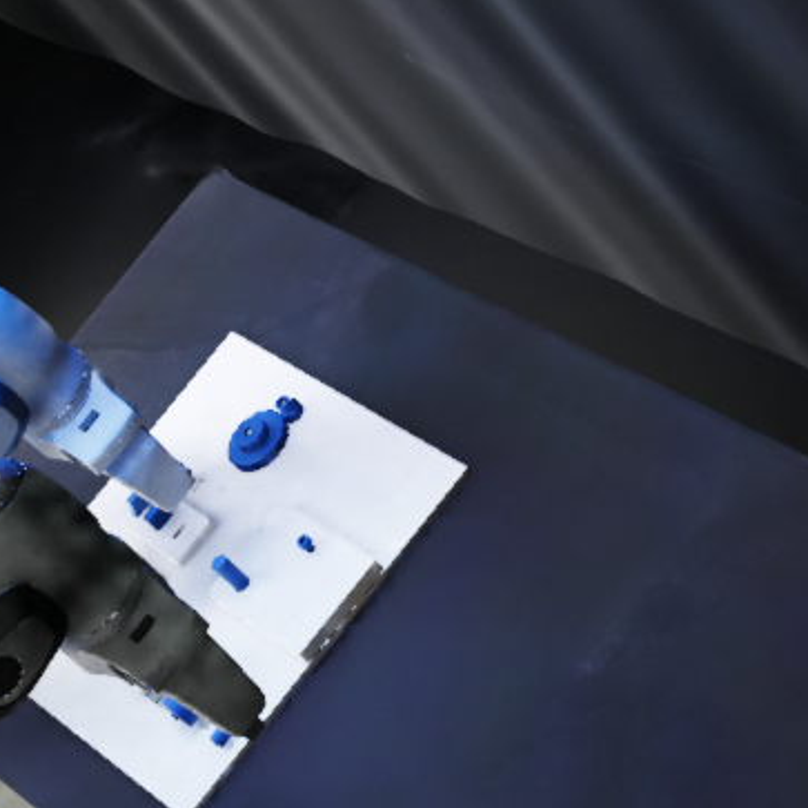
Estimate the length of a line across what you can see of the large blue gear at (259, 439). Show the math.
Physical span ≈ 5.9 cm
Opposite edges: (234, 465), (281, 418)
Span in the image = √((281 − 234)² + (465 − 418)²) = 66 px
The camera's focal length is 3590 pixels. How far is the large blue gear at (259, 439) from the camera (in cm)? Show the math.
Distance = focal length × physical span ÷ span in the image = 3590 × 5.9 ÷ 66 = 320.9 cm
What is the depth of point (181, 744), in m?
3.08
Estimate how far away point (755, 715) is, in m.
2.73
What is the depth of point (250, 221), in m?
3.46
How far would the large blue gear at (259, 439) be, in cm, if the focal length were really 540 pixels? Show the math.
Distance = focal length × physical span ÷ span in the image = 540 × 5.9 ÷ 66 = 48.3 cm
